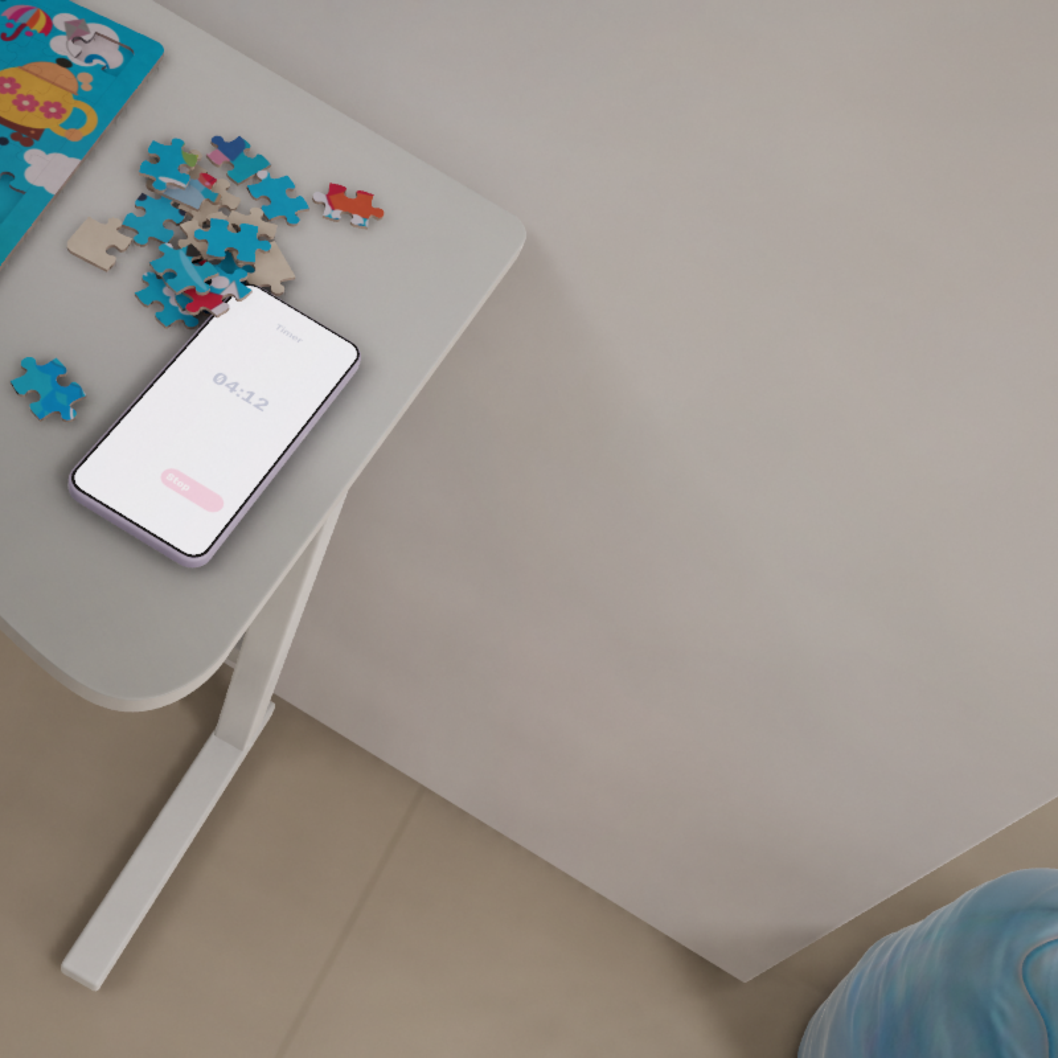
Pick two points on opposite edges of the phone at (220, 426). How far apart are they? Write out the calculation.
Actual size ≈ 8.2 cm
Edges: (156, 376), (278, 471)
Size in pixels = √((278 − 156)² + (471 − 376)²) = 155 px
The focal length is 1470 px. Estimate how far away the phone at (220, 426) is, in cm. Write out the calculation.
Distance = focal length × actual size / size in pixels = 1470 × 8.2 / 155 = 77.8 cm
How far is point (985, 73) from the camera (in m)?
0.706
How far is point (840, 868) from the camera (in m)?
1.274
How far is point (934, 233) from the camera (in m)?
0.781
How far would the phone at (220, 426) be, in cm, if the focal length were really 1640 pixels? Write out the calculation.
Distance = focal length × actual size / size in pixels = 1640 × 8.2 / 155 = 86.8 cm
